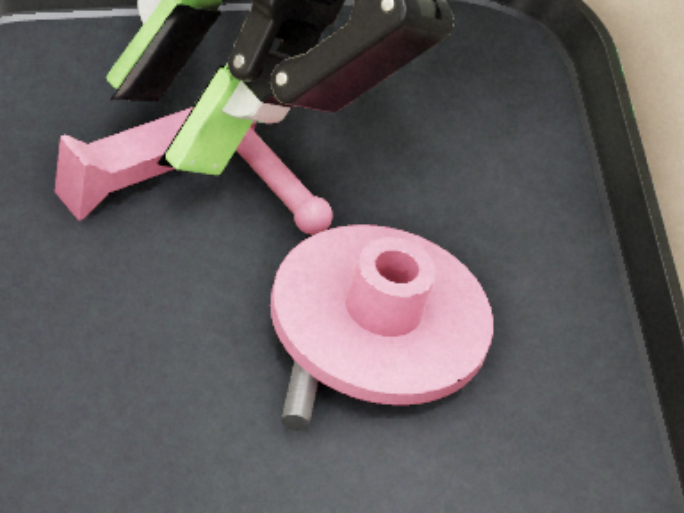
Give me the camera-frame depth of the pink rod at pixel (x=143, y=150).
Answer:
0.981 meters.
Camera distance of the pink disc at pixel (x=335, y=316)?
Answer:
0.939 meters.
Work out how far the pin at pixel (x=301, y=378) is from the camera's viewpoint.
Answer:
0.927 meters.
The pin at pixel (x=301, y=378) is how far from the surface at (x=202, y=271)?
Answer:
0.062 meters.
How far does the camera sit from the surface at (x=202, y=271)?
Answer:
0.966 meters.
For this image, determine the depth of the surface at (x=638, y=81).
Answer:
1.044 meters.
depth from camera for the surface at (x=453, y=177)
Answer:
1.001 meters.
